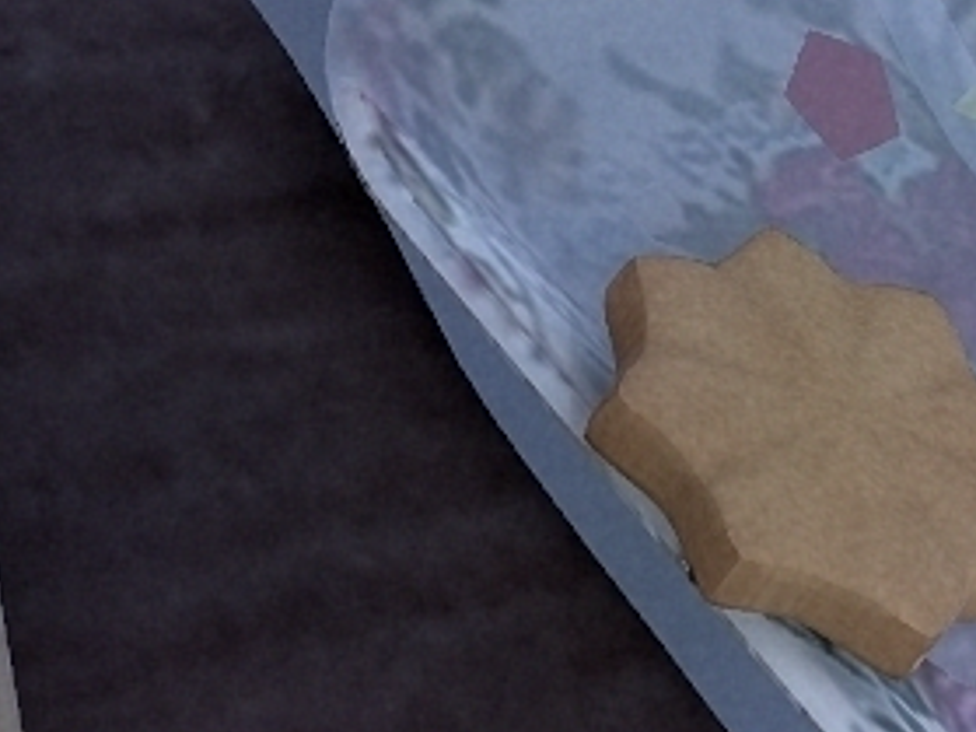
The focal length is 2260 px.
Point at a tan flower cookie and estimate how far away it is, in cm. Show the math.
Location: (855, 460)
Opposite edges: (662, 256), (961, 623)
Size in pixels = √((961 - 662)² + (623 - 256)²) = 473 px
Actual size ≈ 4.0 cm
Distance from the camera = focal length · actual size / size in pixels = 2260 · 4.0 / 473 = 19.1 cm
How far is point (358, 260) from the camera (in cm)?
20.7
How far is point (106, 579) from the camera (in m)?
0.182
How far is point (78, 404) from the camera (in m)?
0.191
